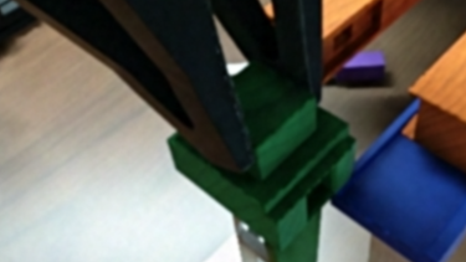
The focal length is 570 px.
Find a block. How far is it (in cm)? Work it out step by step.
Location: (316, 143)
Edges: (233, 214), (336, 115)
Apparent span = √((336 - 233)² + (214 - 115)²) = 143 px
Physical span ≈ 3.8 cm
Distance = focal length · physical span / apparent span = 570 · 3.8 / 143 = 15.1 cm
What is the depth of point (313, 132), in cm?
15.2
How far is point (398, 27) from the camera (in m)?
0.445
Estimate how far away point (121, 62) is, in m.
0.132
